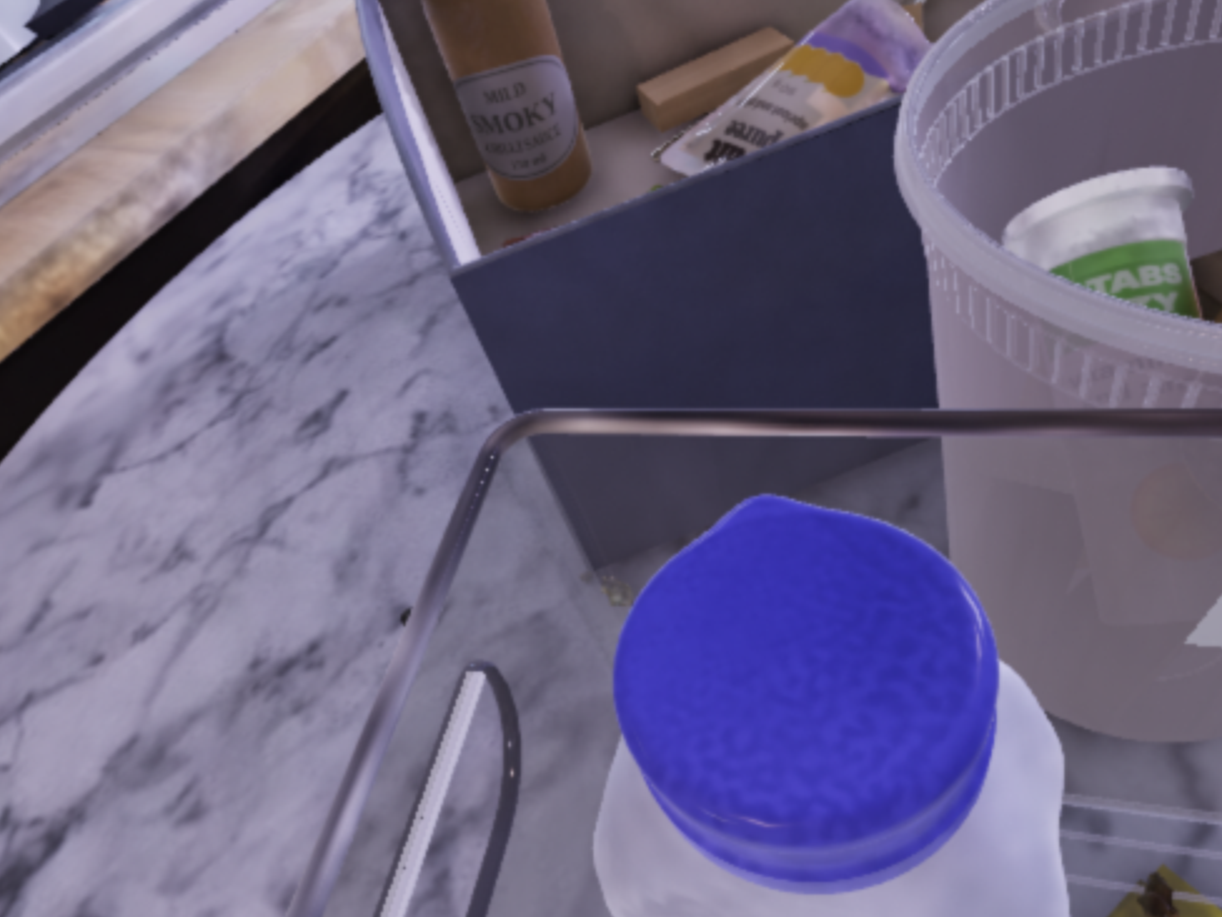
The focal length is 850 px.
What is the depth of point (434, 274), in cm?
39.8
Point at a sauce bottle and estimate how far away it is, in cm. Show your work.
Position in the image: (524, 171)
Endpoints: (460, 102), (565, 72)
Size in pixels = sqrt((565 - 460)^2 + (102 - 72)^2) = 109 px
Actual size: about 4.7 cm
Distance from the camera = focal length * actual size / size in pixels = 850 * 4.7 / 109 = 36.7 cm
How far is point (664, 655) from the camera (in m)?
0.089
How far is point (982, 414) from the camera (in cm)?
11.2
